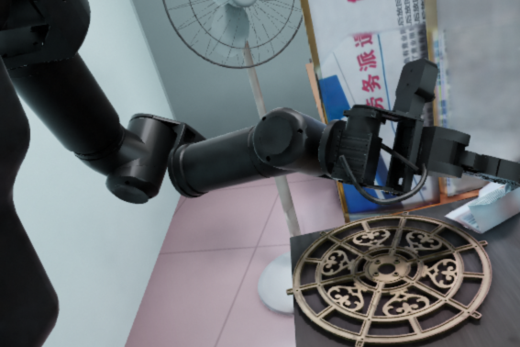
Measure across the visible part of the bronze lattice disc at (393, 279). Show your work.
Real size ≈ 26.1 cm
Edges: (294, 296), (490, 263)
Apparent size = √((490 − 294)² + (296 − 263)²) = 199 px
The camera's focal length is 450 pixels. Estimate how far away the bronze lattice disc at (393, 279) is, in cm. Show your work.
Depth = focal length × real size / apparent size = 450 × 26.1 / 199 = 59.0 cm
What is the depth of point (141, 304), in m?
1.89
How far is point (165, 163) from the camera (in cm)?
68.0
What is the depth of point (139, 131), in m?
0.67
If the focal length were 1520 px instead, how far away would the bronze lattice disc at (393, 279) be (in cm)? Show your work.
Depth = focal length × real size / apparent size = 1520 × 26.1 / 199 = 199.4 cm
